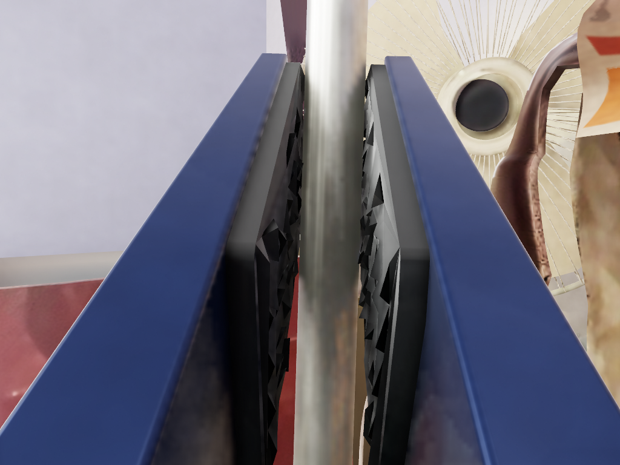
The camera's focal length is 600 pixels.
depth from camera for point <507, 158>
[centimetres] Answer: 34.8 cm
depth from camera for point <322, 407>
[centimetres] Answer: 7.9 cm
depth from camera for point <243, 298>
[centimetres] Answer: 4.1 cm
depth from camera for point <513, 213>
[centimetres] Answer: 34.6 cm
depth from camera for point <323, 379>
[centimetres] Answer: 7.8 cm
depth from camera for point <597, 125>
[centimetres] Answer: 29.8 cm
